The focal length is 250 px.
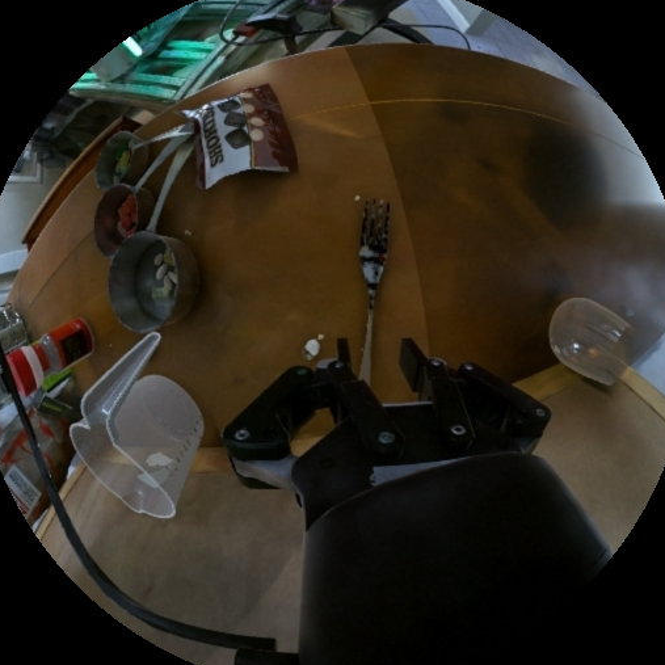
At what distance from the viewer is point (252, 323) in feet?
0.696

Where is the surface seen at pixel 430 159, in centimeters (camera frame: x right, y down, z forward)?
(8.3, -14.6, 16.1)

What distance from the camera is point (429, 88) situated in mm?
133

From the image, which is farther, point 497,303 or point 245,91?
point 497,303

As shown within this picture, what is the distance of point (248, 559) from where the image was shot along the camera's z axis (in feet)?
0.433

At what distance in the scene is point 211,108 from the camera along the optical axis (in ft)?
0.379

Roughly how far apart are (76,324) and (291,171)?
0.317 meters

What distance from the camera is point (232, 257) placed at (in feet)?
0.630

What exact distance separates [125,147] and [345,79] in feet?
0.749

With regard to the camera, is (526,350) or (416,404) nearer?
(416,404)

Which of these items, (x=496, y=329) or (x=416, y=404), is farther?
(x=496, y=329)

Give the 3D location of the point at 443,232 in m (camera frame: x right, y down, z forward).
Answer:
(0.094, -0.084, 0.183)

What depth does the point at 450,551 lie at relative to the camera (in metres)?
0.022

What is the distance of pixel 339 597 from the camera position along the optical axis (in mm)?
23

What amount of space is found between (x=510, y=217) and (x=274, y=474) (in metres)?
0.264

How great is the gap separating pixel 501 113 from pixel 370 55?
13.9cm

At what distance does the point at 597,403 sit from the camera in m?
0.148
